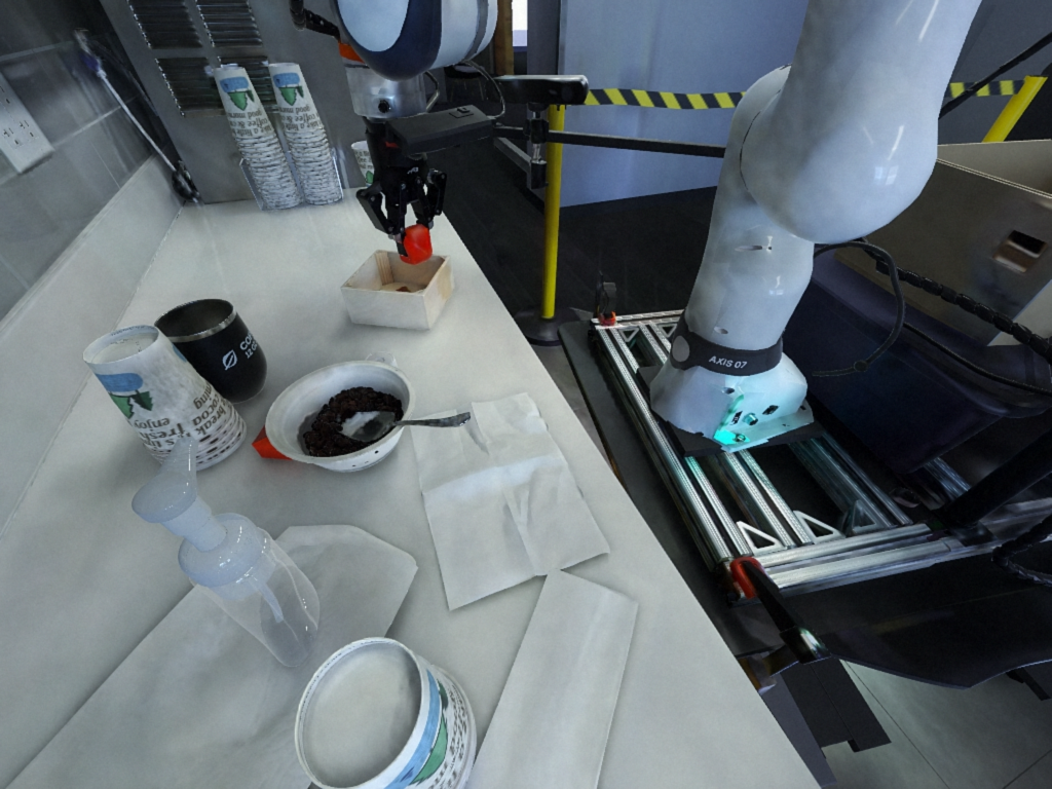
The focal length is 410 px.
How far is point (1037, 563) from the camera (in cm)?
48.5
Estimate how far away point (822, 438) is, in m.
0.578
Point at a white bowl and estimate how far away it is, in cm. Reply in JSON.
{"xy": [289, 412], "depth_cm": 46.3}
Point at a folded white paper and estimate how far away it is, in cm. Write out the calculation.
Location: (566, 685)
Edge pixels: (508, 677), (612, 717)
Size in the image = sqrt((612 - 508)^2 + (717 - 677)^2) = 111 px
Real size: about 7.9 cm
Distance = focal length * real size / size in the image = 410 * 7.9 / 111 = 29.2 cm
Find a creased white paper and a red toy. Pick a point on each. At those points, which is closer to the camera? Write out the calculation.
Creased white paper: at (477, 478), depth: about 43.9 cm
Red toy: at (416, 254), depth: about 61.6 cm
Comparison: 43.9 < 61.6
Closer: creased white paper
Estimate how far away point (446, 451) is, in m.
0.473
